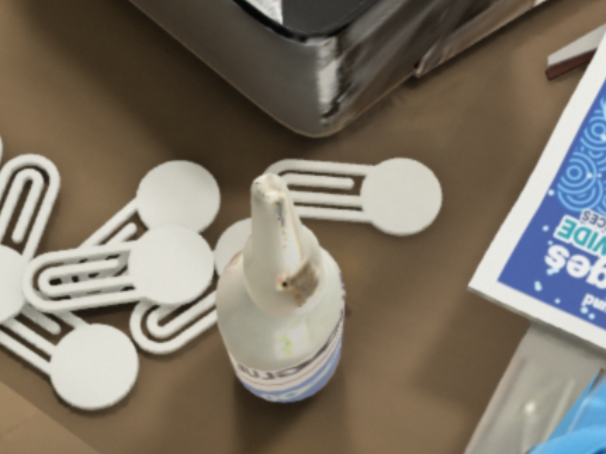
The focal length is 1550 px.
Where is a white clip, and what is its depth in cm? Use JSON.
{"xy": [196, 204], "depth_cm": 57.8}
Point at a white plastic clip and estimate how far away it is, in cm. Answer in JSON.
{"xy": [407, 201], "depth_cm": 58.5}
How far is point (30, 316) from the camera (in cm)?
55.5
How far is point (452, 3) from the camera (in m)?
0.58
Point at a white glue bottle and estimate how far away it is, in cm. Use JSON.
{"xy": [301, 370], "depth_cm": 50.7}
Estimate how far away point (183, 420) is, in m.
0.55
